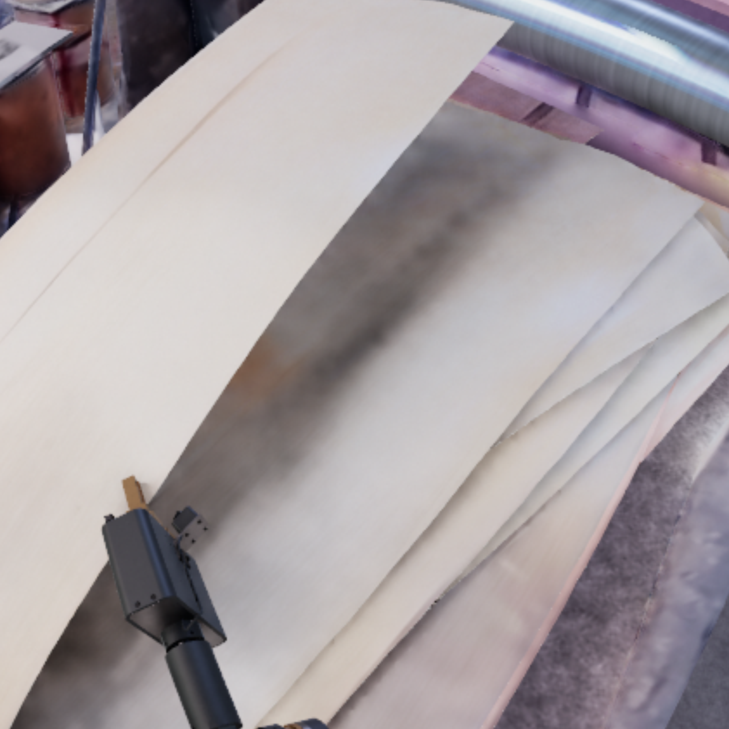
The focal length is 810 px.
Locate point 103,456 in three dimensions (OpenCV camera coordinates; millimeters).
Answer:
(-263, 89, 784)

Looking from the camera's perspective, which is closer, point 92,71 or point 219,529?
point 219,529

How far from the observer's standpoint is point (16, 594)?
709 mm

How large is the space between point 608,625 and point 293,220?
60.8 cm

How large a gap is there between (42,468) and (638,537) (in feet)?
2.373

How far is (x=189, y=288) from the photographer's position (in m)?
0.880

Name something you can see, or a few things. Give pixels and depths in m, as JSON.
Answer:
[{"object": "wide veneer sheet", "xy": [407, 603], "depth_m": 0.820}, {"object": "tan veneer sheet", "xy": [257, 175], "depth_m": 0.974}]

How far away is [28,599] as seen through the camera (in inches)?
27.75

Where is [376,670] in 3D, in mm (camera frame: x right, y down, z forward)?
(6, 310, 787)

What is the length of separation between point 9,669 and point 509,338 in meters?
0.696

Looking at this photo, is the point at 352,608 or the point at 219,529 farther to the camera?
the point at 219,529

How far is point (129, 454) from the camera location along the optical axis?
78.2cm

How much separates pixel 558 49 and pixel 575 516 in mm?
897

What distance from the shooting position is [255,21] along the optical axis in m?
1.284

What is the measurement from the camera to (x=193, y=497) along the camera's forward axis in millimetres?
893

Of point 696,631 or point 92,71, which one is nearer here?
point 696,631

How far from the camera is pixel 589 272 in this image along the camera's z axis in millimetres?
1109

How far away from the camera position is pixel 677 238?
118.9 centimetres
